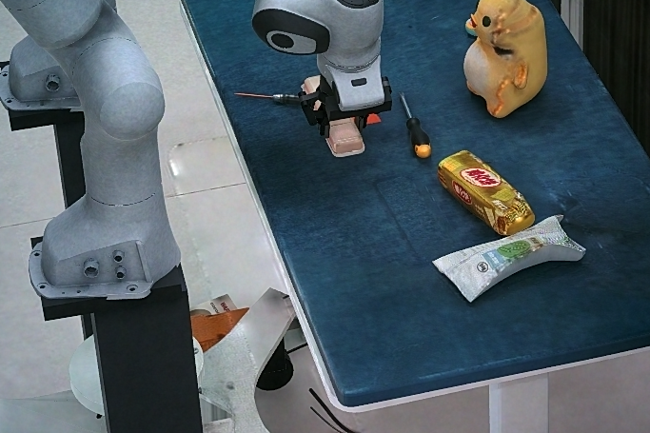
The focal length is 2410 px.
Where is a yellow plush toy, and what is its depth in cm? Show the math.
Location: (512, 72)
Endpoints: (468, 49), (547, 49)
Span in the image = 547 - 468 = 79 px
True span ≈ 12.6 cm
Distance = focal length * true span / span in the image = 2410 * 12.6 / 79 = 384.4 cm
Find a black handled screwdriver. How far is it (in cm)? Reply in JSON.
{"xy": [417, 136], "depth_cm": 378.0}
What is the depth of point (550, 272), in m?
3.532
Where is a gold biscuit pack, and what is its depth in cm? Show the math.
Location: (468, 182)
Endpoints: (470, 211), (500, 176)
Span in the image = sqrt((500 - 470)^2 + (211 - 176)^2) = 46 px
True span ≈ 7.0 cm
Distance = focal length * true span / span in the image = 2410 * 7.0 / 46 = 366.7 cm
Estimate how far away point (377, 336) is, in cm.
343.0
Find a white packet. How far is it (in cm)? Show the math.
Location: (518, 251)
Endpoints: (452, 281), (567, 236)
Span in the image = sqrt((567 - 452)^2 + (281 - 236)^2) = 123 px
True span ≈ 18.4 cm
Distance = focal length * true span / span in the image = 2410 * 18.4 / 123 = 360.5 cm
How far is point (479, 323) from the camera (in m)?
3.445
